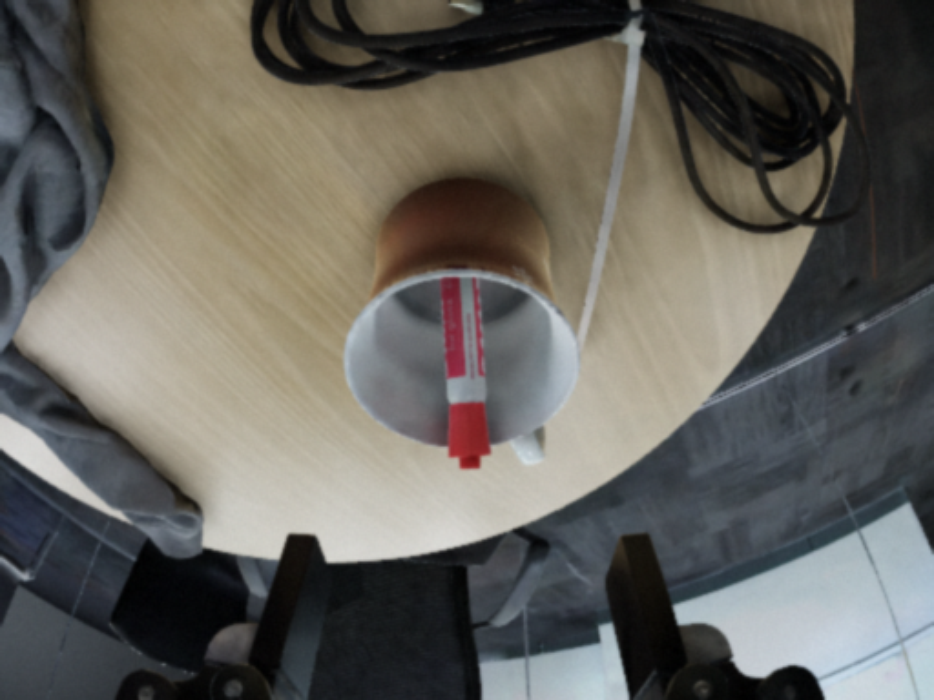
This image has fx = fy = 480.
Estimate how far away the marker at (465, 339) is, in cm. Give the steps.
Physical span ≈ 1.7 cm
Edges: (443, 341), (483, 338)
Span in the image = √((483 - 443)² + (341 - 338)²) = 40 px
Depth = focal length × physical span / span in the image = 480 × 1.7 / 40 = 20.4 cm
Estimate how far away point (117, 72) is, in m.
0.174
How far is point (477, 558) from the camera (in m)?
1.012
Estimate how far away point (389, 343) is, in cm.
22.6
